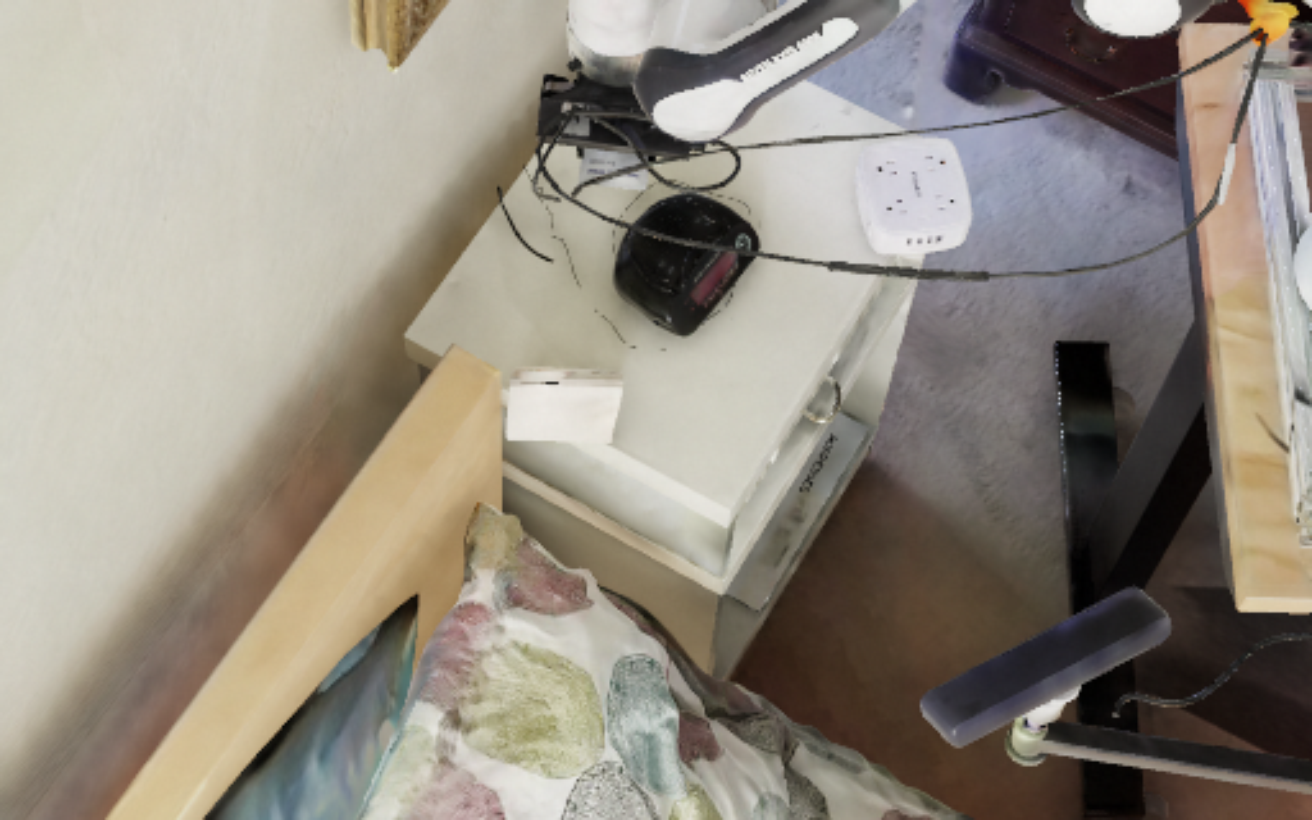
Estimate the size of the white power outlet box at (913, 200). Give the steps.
Physical span ~ 11.6 cm
Edge pixels: (913, 138), (913, 253)
Span in pixels = 253 - 138 = 115 px
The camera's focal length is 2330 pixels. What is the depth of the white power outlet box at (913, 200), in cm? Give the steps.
Depth = focal length * physical span / span in pixels = 2330 * 11.6 / 115 = 235.0 cm
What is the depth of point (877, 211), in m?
2.25
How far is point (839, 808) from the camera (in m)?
2.35
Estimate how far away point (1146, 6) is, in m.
1.67
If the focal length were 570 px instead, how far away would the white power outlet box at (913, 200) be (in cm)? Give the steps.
Depth = focal length * physical span / span in pixels = 570 * 11.6 / 115 = 57.5 cm
